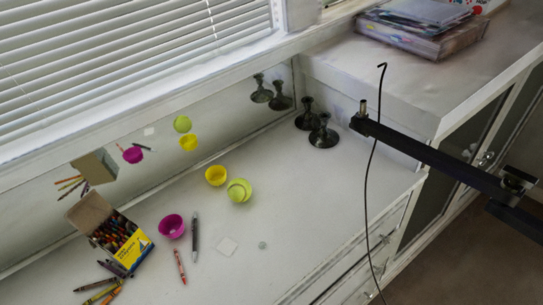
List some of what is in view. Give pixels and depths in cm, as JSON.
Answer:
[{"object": "thick book", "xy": [418, 42], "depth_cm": 74.0}, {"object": "pale blue book", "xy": [441, 11], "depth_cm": 75.1}, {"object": "crayon box", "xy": [96, 206], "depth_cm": 59.3}, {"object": "magazine", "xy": [414, 19], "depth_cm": 76.2}]

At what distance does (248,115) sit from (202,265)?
447mm

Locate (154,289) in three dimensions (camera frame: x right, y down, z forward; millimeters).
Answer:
(-252, 294, 611)

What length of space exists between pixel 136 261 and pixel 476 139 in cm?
112.3

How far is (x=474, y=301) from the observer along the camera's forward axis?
4.179 feet

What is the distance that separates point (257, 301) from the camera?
1.868 ft

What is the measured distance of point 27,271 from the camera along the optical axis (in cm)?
67.9

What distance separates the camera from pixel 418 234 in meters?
1.30

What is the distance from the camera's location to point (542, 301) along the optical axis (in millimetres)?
1243

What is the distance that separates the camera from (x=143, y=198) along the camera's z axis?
2.609ft

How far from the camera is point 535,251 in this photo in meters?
1.39

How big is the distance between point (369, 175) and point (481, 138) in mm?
581

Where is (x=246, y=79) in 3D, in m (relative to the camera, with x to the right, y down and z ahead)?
(-0.069, -0.205, 0.794)

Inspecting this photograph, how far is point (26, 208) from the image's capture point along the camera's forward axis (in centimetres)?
63.5

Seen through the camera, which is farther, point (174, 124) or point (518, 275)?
point (518, 275)

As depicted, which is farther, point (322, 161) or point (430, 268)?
point (430, 268)

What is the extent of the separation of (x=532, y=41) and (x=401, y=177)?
490mm

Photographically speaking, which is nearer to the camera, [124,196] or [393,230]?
[124,196]
